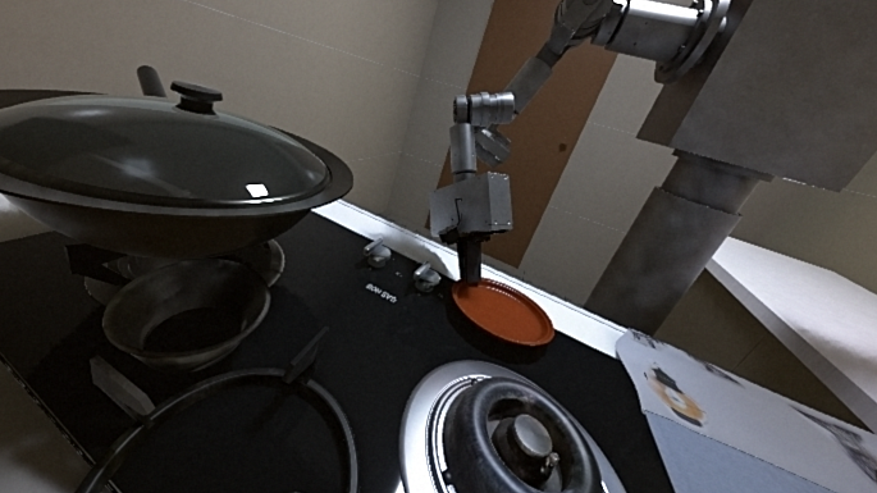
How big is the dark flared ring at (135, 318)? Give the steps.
True size ≈ 12.5 cm
Edges: (138, 358), (234, 262)
Size in pixels = √((234 - 138)² + (358 - 262)²) = 136 px
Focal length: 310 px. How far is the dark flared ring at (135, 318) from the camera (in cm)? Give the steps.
Distance = focal length × true size / size in pixels = 310 × 12.5 / 136 = 28.5 cm
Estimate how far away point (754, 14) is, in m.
0.510
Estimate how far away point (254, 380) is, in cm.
27.7
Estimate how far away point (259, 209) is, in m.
0.256
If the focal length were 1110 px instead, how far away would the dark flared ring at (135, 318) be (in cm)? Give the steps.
Distance = focal length × true size / size in pixels = 1110 × 12.5 / 136 = 102.0 cm
